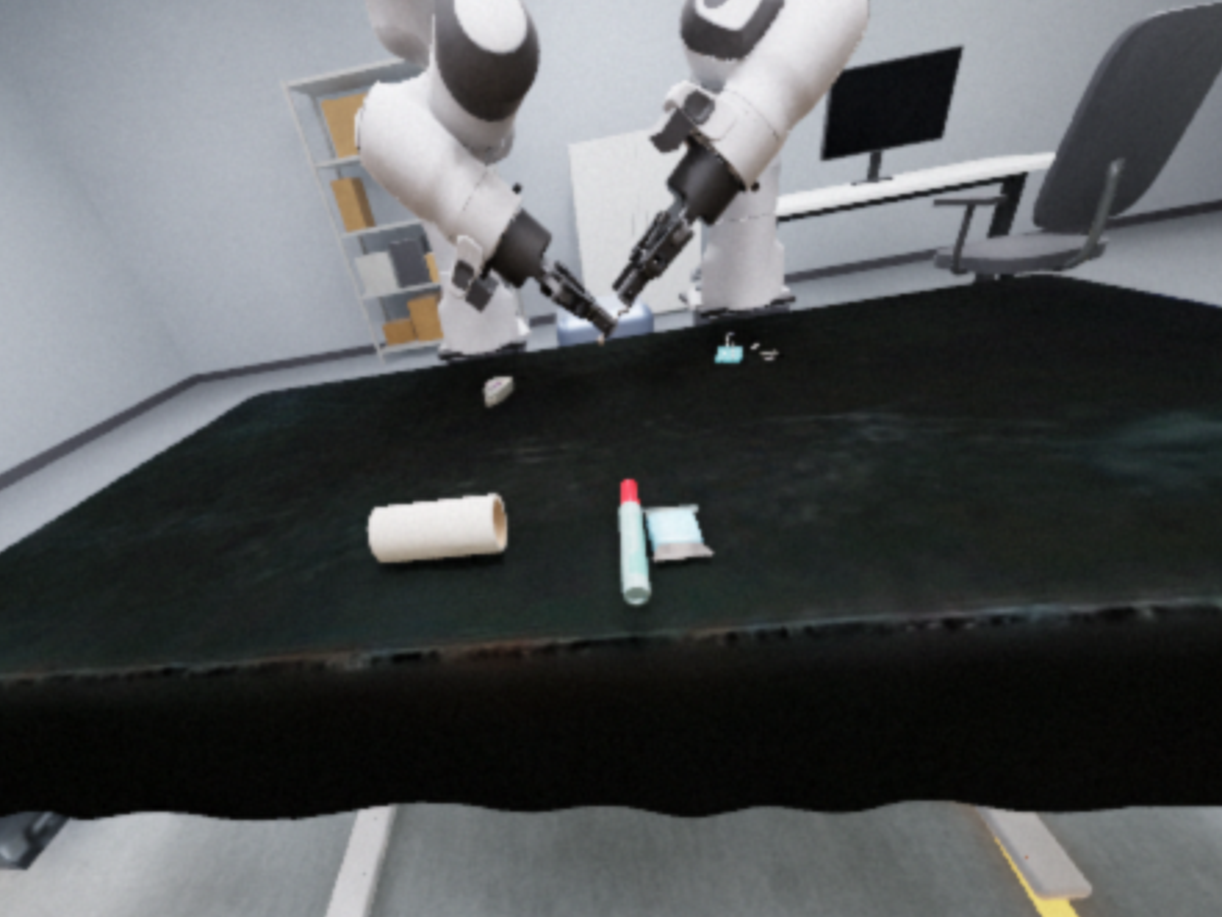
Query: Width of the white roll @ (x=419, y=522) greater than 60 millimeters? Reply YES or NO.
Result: NO
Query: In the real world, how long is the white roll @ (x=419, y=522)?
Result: about 109 millimeters
